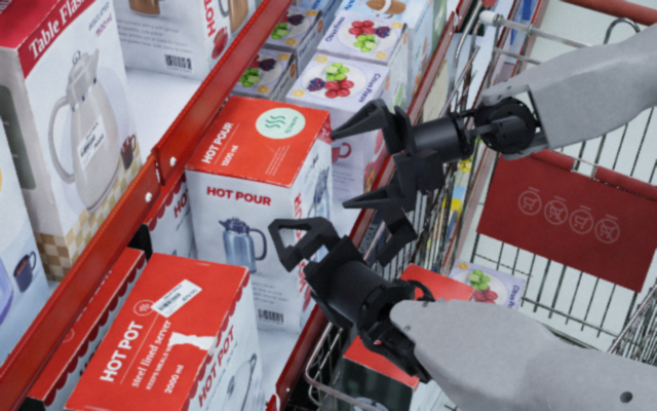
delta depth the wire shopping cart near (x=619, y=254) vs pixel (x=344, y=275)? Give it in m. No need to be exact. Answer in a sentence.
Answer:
That's about 0.5m.
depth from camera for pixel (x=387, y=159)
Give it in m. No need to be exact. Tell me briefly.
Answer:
Roughly 1.5m from the viewpoint.
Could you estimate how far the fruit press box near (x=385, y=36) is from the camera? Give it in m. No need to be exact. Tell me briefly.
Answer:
Estimated at 1.5m.
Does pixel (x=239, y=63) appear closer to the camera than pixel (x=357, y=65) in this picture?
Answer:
Yes.
